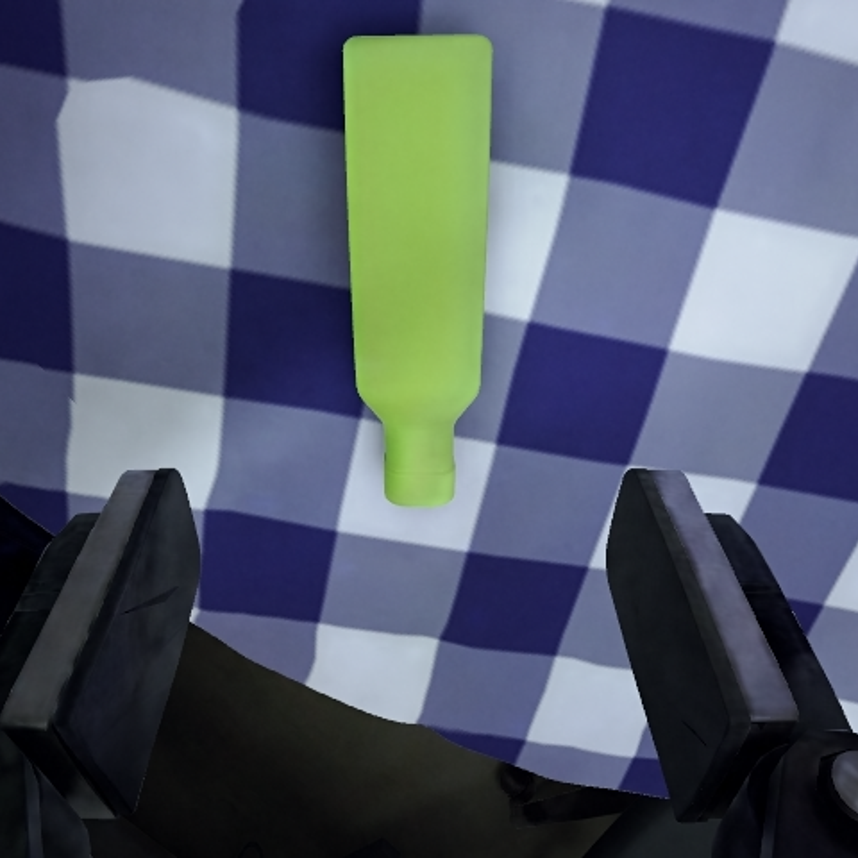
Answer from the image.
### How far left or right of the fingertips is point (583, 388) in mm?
54 mm right

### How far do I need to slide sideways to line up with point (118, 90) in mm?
74 mm left

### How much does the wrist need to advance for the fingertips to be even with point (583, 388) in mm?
99 mm

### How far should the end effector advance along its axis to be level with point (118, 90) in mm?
119 mm

